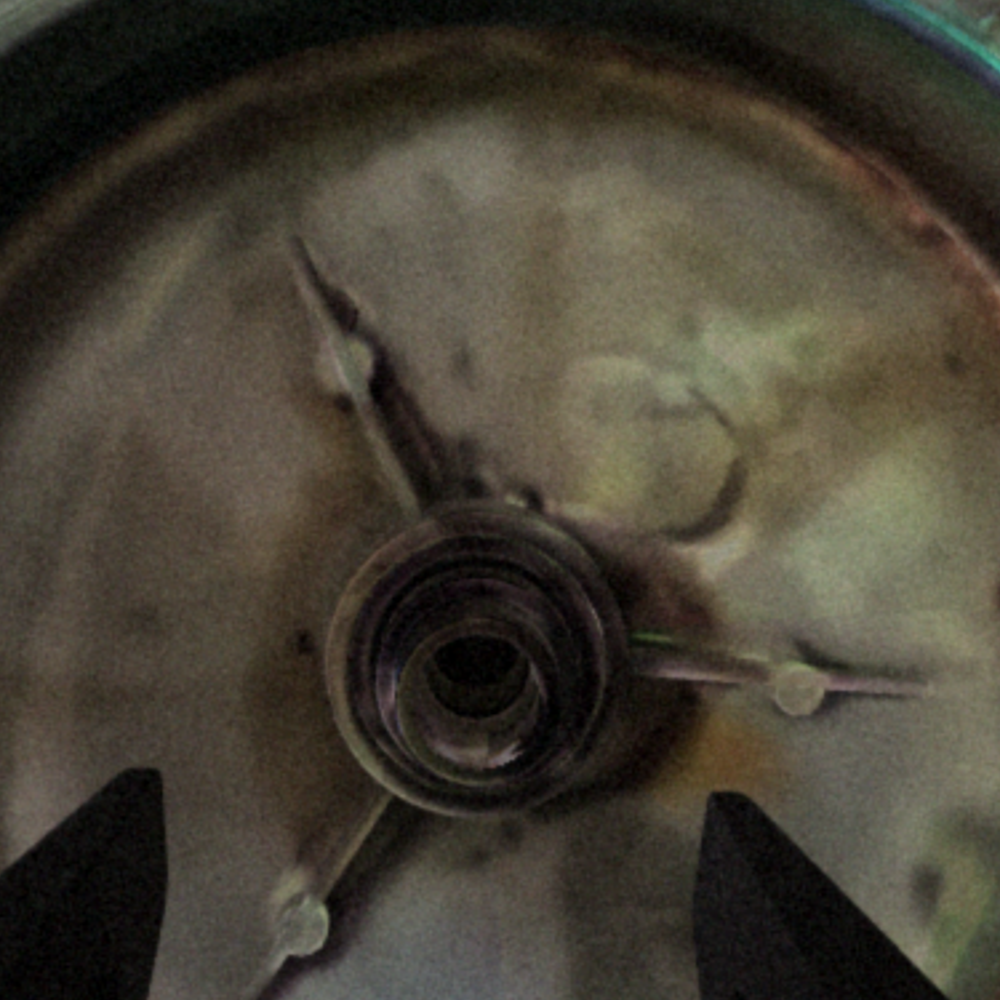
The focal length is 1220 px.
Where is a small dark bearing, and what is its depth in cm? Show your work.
Location: (502, 756)
Endpoints: (402, 601), (551, 750)
Span in pixels = √((551 - 402)² + (750 - 601)²) = 211 px
Actual span ≈ 2.5 cm
Distance = focal length · actual span / span in pixels = 1220 · 2.5 / 211 = 14.5 cm
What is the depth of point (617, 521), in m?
0.168
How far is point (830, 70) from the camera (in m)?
0.147
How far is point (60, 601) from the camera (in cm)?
16.3
